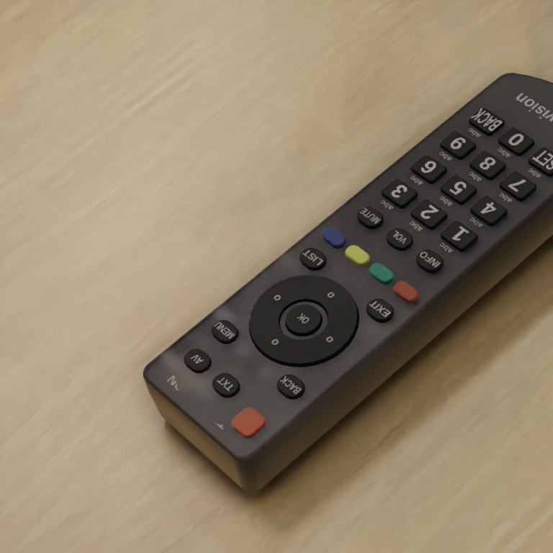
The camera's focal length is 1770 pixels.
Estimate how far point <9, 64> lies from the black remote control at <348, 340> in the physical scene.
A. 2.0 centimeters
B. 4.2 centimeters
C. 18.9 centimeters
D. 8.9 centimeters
C. 18.9 centimeters
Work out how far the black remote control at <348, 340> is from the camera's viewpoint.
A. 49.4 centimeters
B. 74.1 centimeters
A. 49.4 centimeters
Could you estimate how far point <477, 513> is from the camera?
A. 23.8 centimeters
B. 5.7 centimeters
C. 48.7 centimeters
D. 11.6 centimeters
C. 48.7 centimeters
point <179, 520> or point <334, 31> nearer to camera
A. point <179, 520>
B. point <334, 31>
A. point <179, 520>
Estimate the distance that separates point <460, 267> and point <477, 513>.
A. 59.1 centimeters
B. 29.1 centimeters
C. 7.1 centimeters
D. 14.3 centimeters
C. 7.1 centimeters
